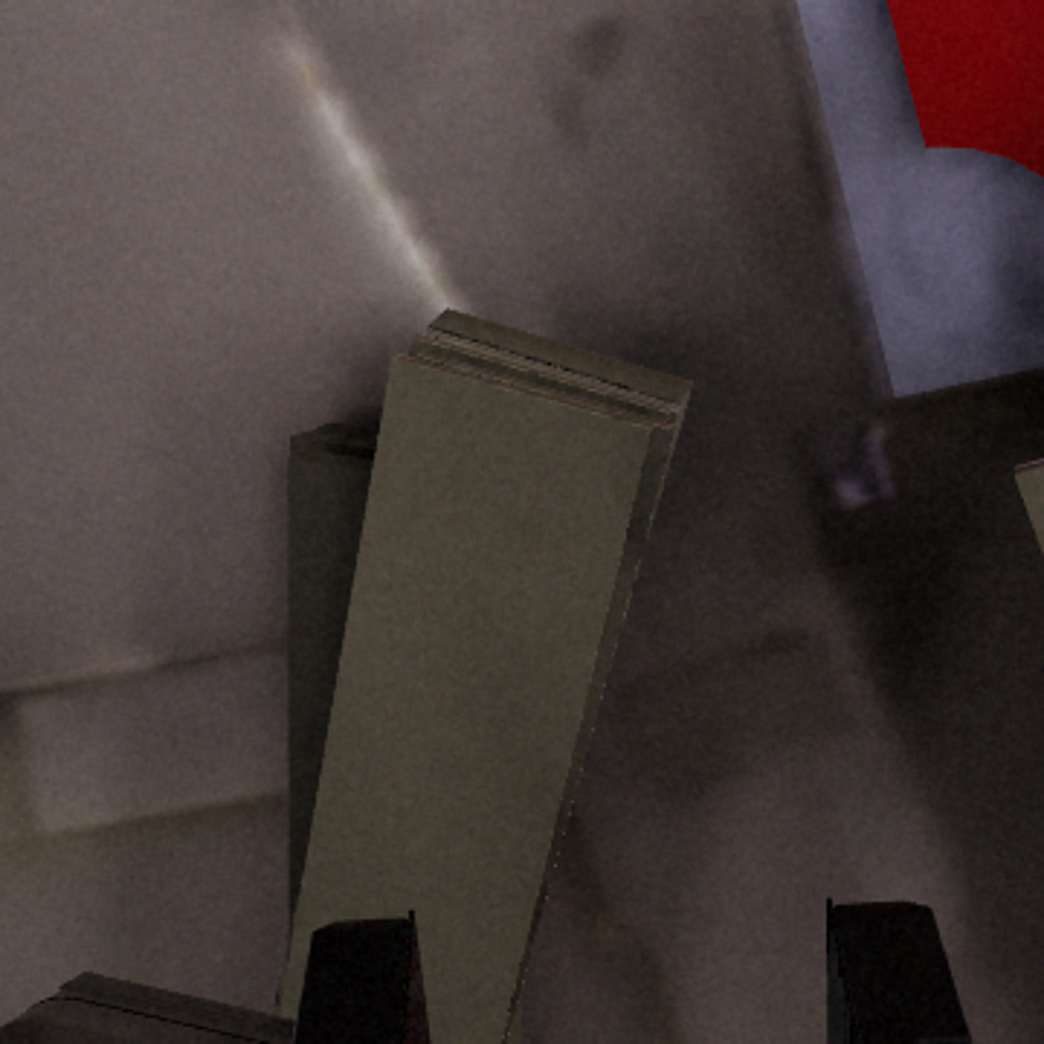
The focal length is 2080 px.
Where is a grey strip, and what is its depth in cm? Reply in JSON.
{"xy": [450, 714], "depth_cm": 32.2}
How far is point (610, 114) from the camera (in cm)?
31.1
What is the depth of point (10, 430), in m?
0.363
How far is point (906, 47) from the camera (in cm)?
29.1
